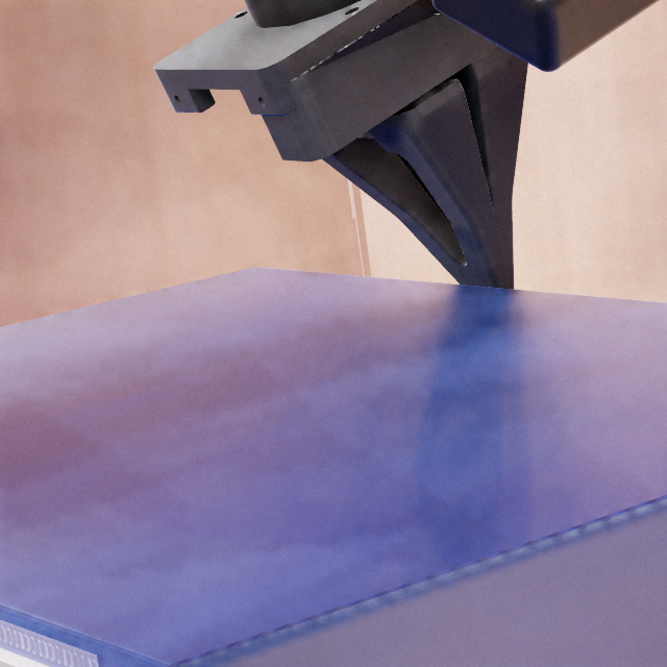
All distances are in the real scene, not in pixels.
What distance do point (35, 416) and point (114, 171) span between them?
24.5cm

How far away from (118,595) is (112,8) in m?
0.419

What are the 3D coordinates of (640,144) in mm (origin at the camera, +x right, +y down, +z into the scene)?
(99, -61, 762)

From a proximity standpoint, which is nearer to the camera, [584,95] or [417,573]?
[417,573]

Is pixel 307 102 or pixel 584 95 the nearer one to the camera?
pixel 307 102

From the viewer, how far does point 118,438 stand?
522mm

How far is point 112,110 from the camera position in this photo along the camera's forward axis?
79.0 centimetres

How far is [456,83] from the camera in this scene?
24.03 inches

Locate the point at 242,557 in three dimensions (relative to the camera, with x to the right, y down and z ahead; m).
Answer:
(-0.016, 0.039, 0.413)

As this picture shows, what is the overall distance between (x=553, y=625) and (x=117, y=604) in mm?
74

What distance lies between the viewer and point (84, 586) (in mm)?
408

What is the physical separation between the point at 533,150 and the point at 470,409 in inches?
12.04

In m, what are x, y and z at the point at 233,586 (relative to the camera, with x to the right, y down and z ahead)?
(-0.017, 0.042, 0.395)

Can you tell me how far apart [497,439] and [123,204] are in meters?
0.343

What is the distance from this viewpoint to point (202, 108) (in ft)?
2.053

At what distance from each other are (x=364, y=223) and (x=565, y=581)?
474 mm

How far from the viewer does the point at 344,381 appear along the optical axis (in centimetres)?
55.0

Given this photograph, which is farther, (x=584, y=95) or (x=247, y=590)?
(x=584, y=95)

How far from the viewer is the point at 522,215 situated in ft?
2.651

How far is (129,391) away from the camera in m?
0.574

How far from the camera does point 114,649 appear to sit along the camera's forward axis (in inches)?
14.59

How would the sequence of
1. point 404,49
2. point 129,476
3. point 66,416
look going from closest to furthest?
point 129,476 < point 66,416 < point 404,49

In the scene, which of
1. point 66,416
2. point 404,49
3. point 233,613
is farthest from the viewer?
point 404,49
